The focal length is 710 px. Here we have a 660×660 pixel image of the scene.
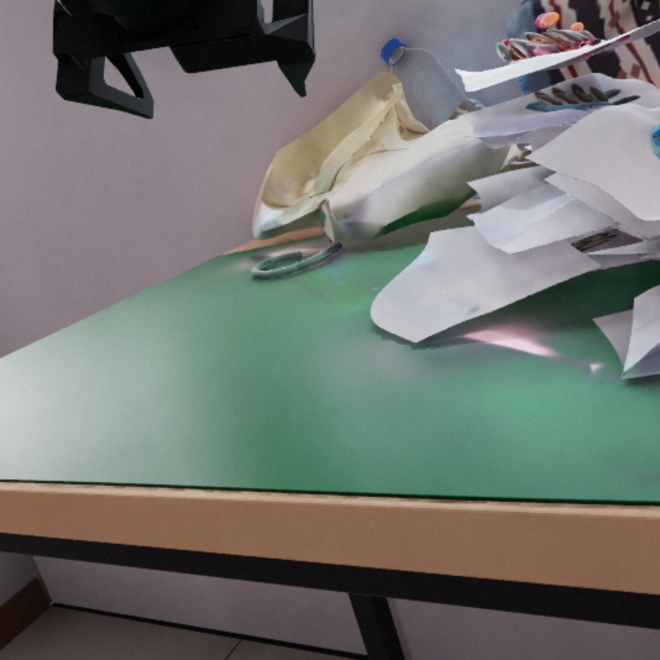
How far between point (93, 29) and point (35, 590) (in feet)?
5.250

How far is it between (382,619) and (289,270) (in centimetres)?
67.2

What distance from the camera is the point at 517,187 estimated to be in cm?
46.3

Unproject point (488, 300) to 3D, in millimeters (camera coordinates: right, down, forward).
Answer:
(80, -15, 355)

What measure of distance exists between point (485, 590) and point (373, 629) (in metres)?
0.901

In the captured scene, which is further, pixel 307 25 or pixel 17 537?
pixel 17 537

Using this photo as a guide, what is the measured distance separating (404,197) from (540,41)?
21.8 centimetres

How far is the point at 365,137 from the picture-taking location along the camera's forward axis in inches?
26.61

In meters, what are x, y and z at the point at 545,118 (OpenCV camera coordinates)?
(0.125, -0.123, 0.404)

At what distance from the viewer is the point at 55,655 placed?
4.929ft

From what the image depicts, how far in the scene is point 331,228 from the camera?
2.267ft

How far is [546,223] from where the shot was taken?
1.207ft

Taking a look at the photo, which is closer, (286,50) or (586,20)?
(286,50)

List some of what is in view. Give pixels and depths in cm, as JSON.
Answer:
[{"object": "grey cord", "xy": [257, 270], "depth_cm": 70.0}, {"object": "beige cloth bag", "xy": [393, 165], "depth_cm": 65.6}, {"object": "white paper card", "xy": [430, 302], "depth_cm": 38.5}]

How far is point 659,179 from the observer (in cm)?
28.7

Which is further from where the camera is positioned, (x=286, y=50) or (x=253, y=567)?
(x=286, y=50)

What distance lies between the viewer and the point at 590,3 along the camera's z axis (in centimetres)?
61.8

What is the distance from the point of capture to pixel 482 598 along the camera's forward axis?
272mm
